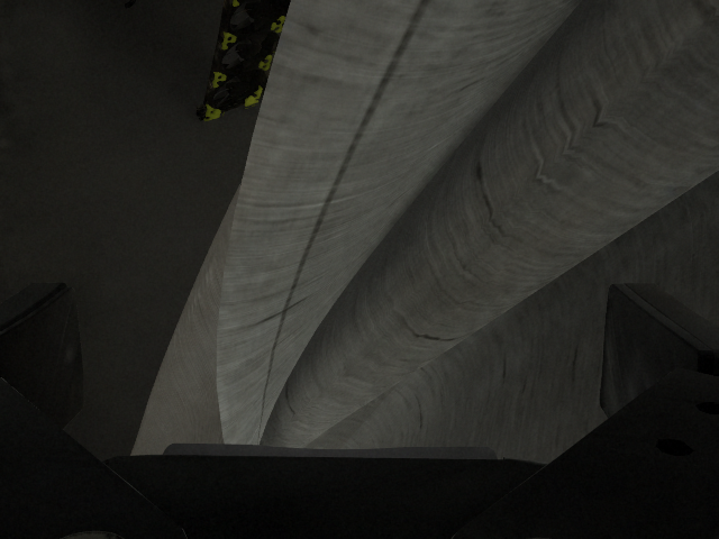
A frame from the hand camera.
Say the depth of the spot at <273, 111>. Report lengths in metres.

About 0.133 metres.

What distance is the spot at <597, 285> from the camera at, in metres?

About 0.315 metres.

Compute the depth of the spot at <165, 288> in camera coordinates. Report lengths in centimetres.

About 153.3 centimetres.

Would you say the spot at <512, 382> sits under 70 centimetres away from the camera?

Yes.

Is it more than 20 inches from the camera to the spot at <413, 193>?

No.

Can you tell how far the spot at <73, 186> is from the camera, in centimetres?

About 155.2 centimetres.

